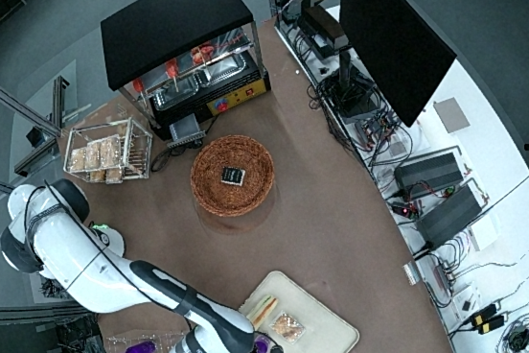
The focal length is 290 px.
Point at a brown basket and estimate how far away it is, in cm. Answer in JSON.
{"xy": [263, 160], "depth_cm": 103.4}
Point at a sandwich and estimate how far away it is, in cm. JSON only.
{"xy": [257, 316], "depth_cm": 82.1}
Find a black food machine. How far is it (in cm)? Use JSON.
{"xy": [198, 7], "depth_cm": 80.3}
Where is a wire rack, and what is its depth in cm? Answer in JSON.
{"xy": [139, 125], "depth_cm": 106.1}
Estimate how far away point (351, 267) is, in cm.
90.6
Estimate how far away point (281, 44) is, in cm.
123.6
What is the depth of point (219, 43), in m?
0.94
